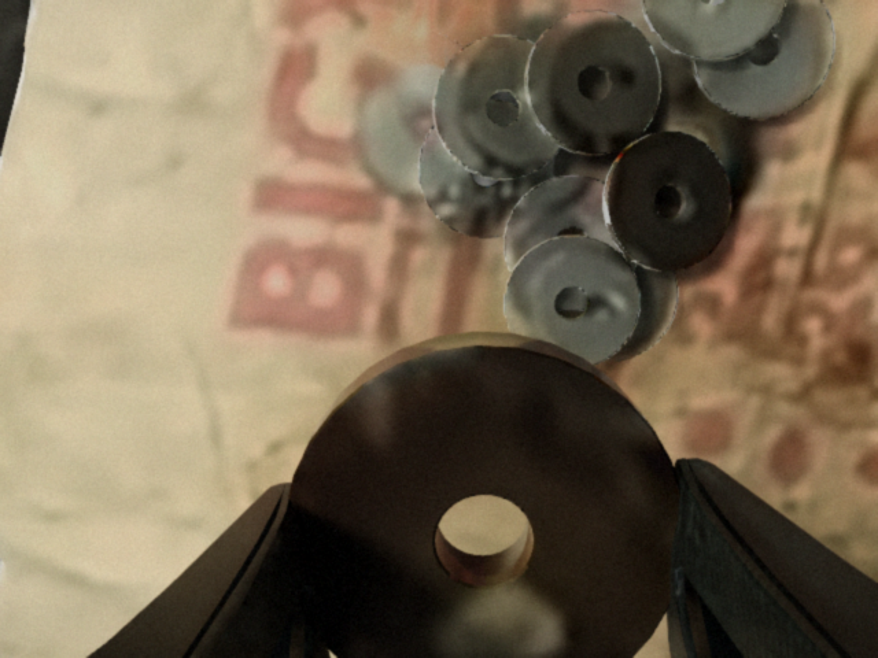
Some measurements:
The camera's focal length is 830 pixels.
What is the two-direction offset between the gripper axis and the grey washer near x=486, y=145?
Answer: 0.5cm right, 1.5cm up
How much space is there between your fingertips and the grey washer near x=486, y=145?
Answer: roughly 9.1cm
